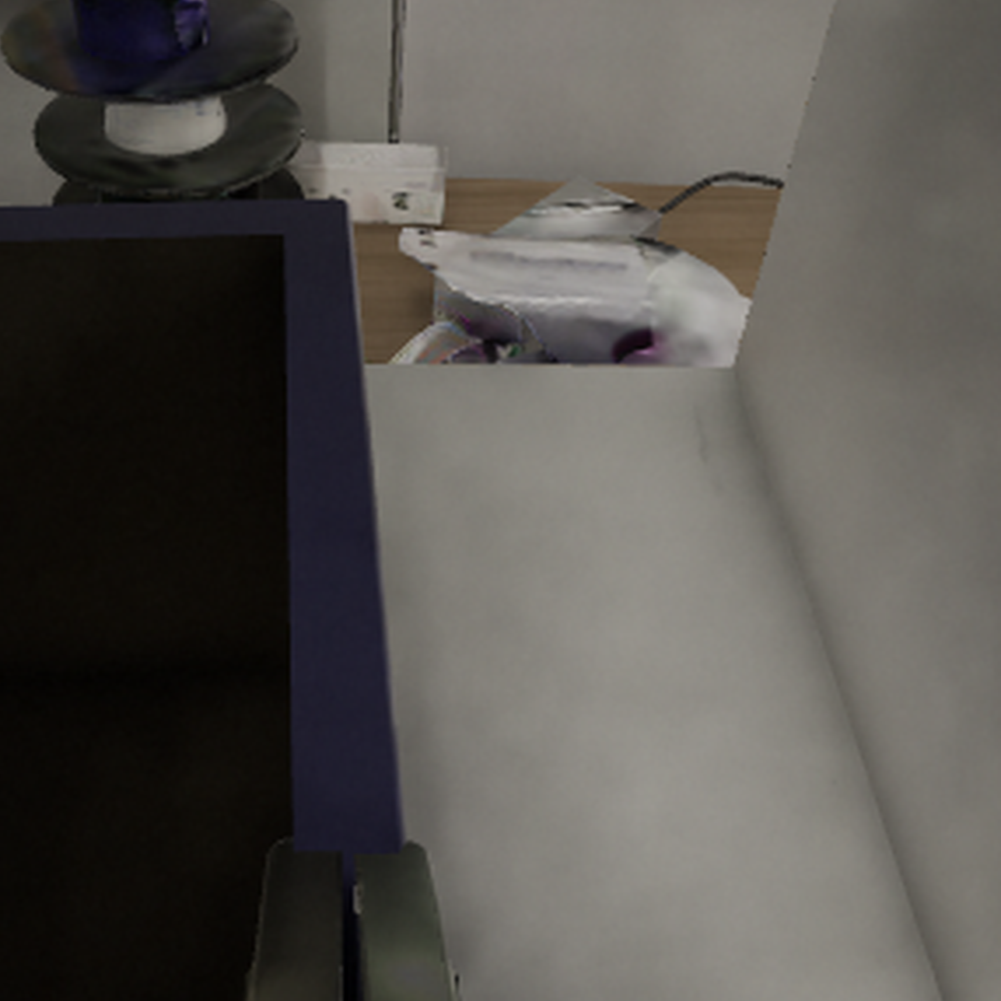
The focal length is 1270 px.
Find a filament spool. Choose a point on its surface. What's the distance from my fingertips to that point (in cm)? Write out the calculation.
Where the fingertips would meet: pixel (350, 937), depth ~ 12.3 cm
Filament spool: pixel (211, 131), depth ~ 93.2 cm
Ahead = object depth - fingertip depth = 93.2 - 12.3 = 80.9 cm
Right of the fingertips ~ -8.8 cm
Down from the fingertips ~ -39.4 cm
Distance = sqrt(ahead**2 + right**2 + down**2) = sqrt(80.9**2 + (-8.8)**2 + (-39.4)**2) = 90.4 cm
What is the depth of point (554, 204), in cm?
100.3
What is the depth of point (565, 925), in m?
0.228
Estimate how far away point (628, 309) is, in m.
0.883
